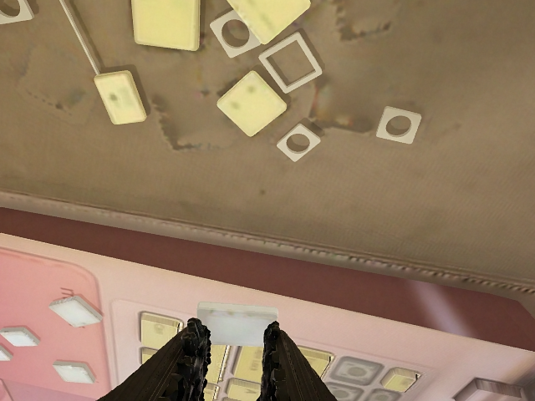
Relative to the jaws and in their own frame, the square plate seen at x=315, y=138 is 0.021 m right, 0.040 m up and 0.038 m forward.
